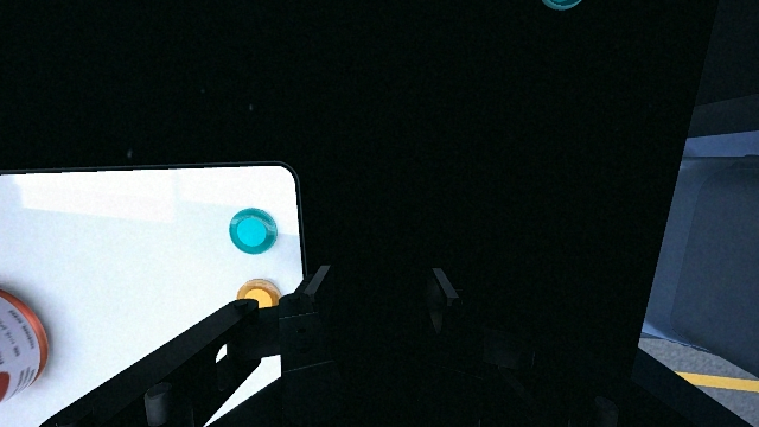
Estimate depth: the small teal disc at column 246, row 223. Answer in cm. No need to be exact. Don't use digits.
Seventeen centimetres.

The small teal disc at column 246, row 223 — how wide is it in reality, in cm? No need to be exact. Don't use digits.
Three centimetres.

